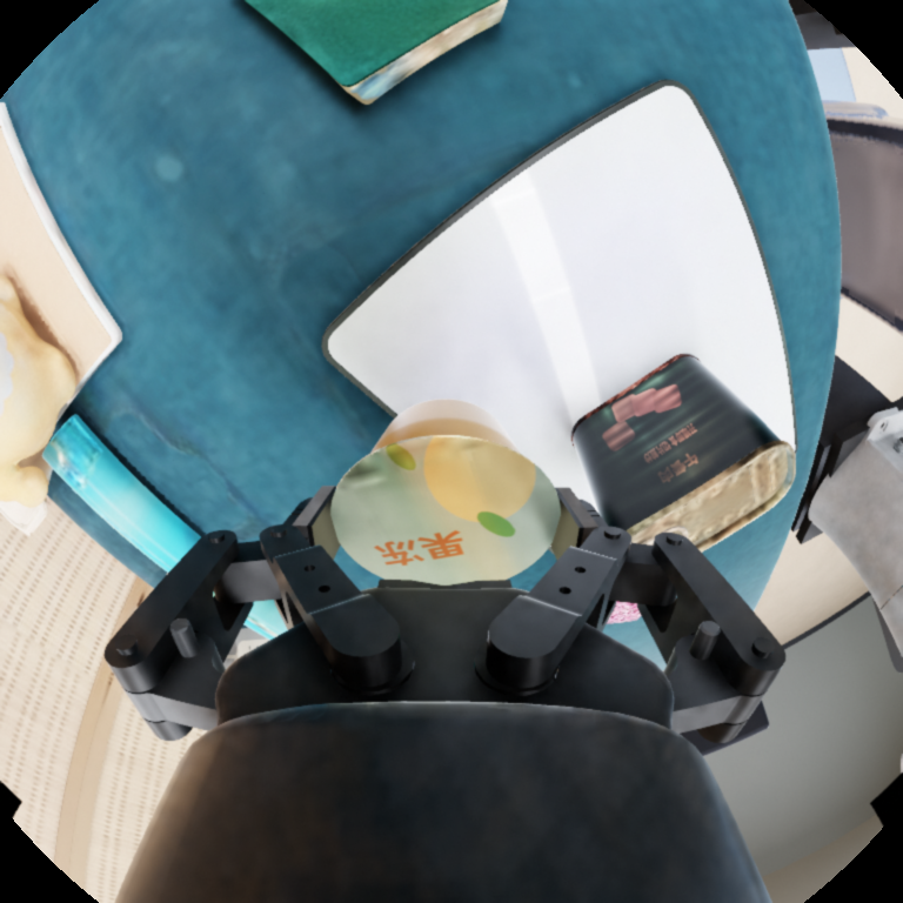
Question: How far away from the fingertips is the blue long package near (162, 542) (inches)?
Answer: about 9.5 inches

